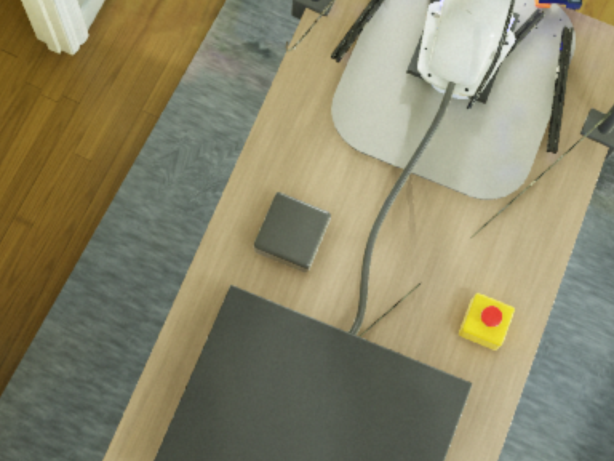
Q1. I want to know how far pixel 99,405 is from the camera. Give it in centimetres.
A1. Roughly 307 cm.

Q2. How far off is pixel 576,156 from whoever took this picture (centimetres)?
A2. Roughly 249 cm.

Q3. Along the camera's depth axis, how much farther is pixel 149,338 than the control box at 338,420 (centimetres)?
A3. Roughly 87 cm.

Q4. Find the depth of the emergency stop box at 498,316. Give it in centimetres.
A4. Roughly 230 cm.

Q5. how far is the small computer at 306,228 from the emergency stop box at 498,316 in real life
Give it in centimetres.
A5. Roughly 40 cm.

